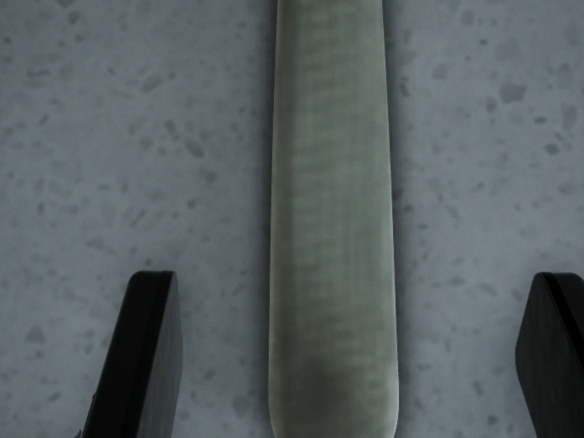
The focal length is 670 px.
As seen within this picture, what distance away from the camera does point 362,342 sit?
129mm

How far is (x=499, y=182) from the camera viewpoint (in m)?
0.142

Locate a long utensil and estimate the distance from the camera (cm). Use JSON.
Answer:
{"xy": [340, 216], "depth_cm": 12.9}

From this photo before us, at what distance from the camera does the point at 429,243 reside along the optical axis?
143 mm

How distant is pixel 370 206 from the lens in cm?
12.9

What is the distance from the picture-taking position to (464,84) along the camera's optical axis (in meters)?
0.142

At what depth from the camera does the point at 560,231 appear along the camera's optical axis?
0.142m

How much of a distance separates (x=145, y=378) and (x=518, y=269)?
9.1 cm

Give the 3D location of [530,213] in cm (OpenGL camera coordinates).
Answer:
(5.1, 0.1, -14.2)

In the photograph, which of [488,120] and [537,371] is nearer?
[537,371]

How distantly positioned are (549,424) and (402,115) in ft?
0.234

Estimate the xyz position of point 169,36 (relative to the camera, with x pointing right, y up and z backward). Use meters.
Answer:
(-0.026, 0.039, -0.143)

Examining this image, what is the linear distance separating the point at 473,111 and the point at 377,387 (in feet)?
0.200

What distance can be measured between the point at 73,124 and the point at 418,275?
0.080 meters

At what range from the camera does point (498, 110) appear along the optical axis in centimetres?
14.2

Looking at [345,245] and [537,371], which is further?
[345,245]

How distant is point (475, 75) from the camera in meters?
0.142
